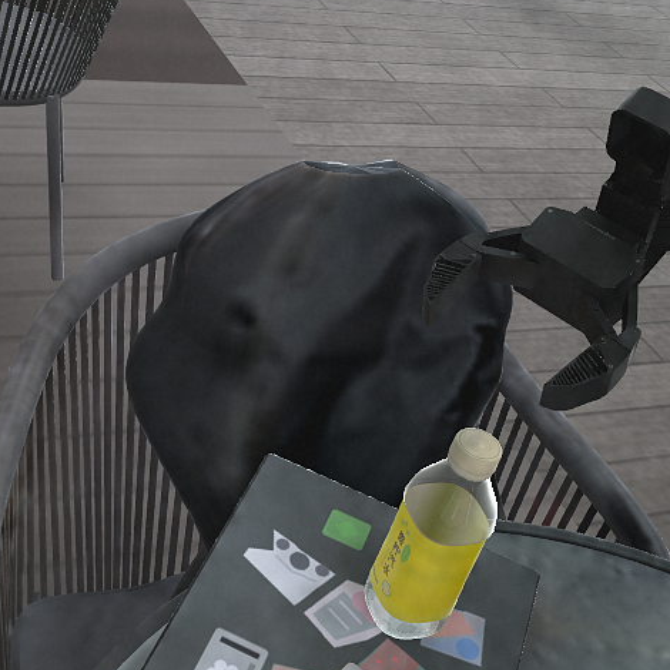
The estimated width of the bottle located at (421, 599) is 0.06 m.
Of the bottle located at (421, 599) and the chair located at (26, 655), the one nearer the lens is the bottle.
